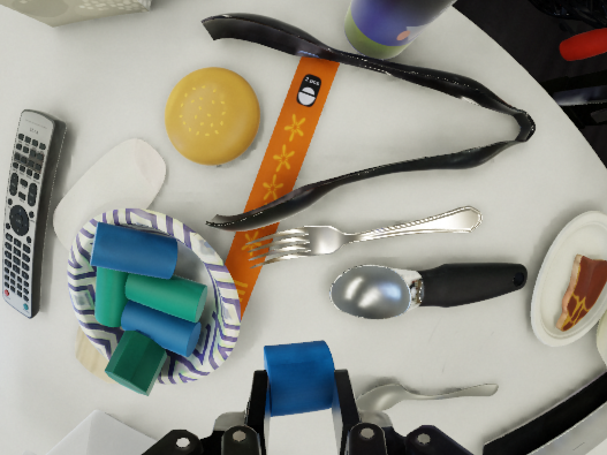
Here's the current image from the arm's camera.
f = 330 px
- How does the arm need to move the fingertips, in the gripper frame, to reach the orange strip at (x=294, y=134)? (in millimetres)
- 2 mm to the left, 118 mm up and 115 mm forward in the gripper frame.
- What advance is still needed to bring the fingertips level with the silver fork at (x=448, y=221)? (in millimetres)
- That'd be 117 mm.
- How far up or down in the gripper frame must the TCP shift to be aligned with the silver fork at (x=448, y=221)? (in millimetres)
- In the tool frame, the vertical correction needed to align with the silver fork at (x=448, y=221) is 54 mm up.
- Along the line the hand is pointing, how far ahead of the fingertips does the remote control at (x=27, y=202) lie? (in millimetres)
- 102 mm from the fingertips.
